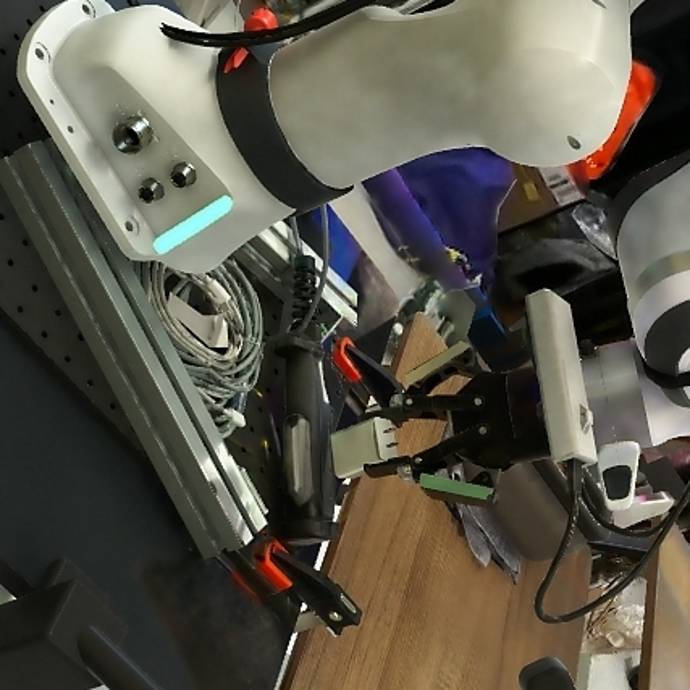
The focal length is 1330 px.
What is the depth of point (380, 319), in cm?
140.3
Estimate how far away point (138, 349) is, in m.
0.969
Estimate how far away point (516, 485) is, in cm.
146.9
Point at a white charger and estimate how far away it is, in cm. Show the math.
Location: (356, 443)
Opposite edges: (333, 459), (394, 436)
Size in the image = sqrt((394 - 333)^2 + (459 - 436)^2) = 65 px
True size: about 5.4 cm
Depth = focal length * true size / size in the image = 1330 * 5.4 / 65 = 110.5 cm
